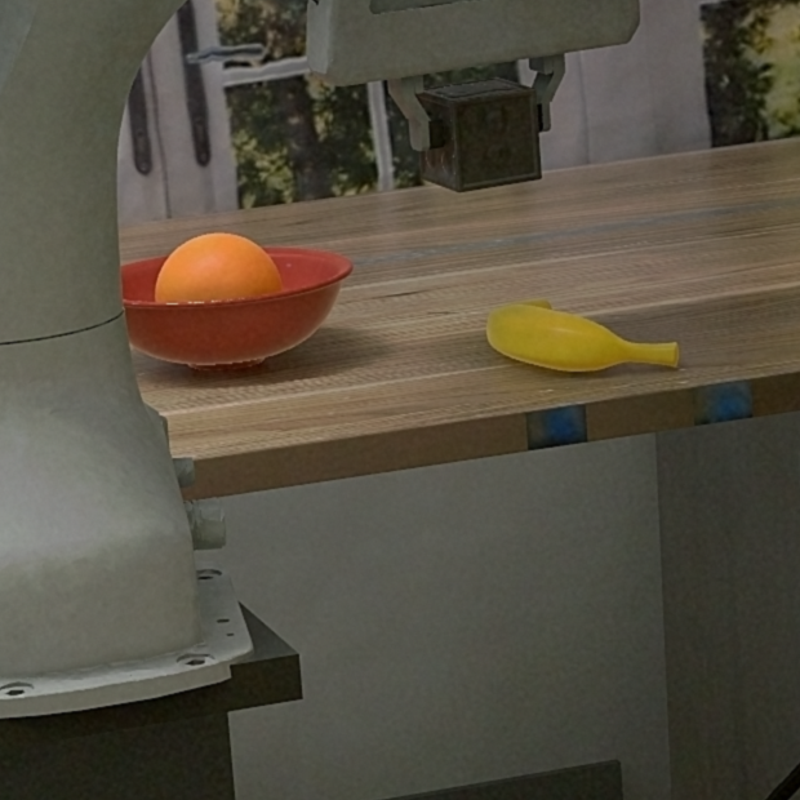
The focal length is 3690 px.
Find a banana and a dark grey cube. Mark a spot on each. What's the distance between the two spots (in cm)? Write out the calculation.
Banana: pixel (524, 321), depth: about 216.1 cm
Dark grey cube: pixel (511, 155), depth: about 215.7 cm
Difference across the image: about 9.8 cm
Depth difference = 216.1 - 215.7 = 0.4 cm
Straight-line distance = sqrt(difference across the image^2 + depth difference^2) = sqrt(9.8^2 + 0.4^2) = 9.8 cm
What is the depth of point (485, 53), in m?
2.141
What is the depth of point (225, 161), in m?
2.776
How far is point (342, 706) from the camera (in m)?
3.730
